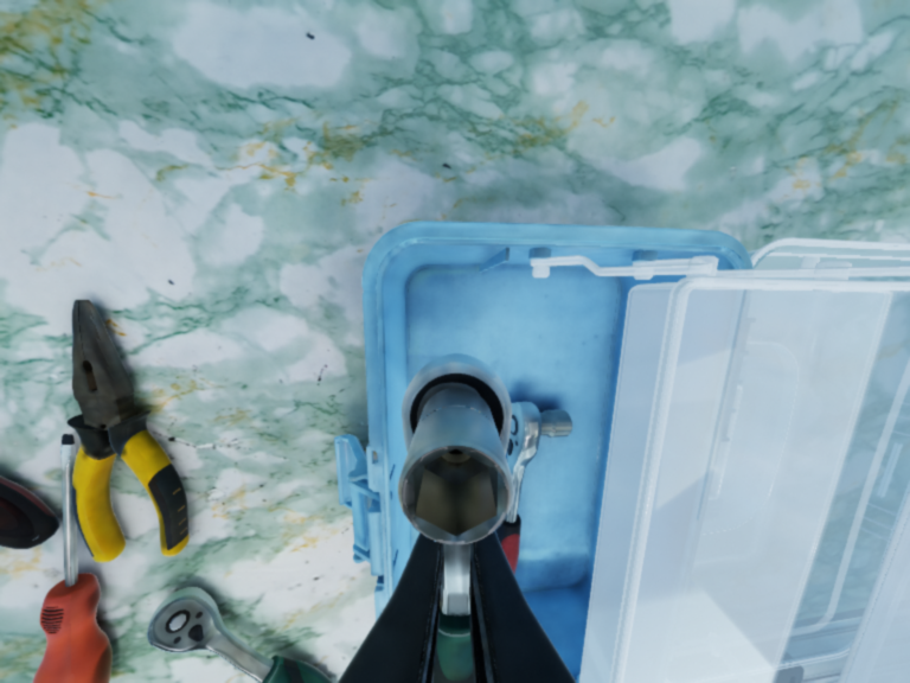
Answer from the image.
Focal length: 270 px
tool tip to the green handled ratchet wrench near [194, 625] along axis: 3.6 cm
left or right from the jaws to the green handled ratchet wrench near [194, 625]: left
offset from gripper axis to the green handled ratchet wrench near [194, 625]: left: 17.5 cm, down: 15.3 cm
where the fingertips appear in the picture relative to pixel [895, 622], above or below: above
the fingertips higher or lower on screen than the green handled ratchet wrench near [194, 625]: higher
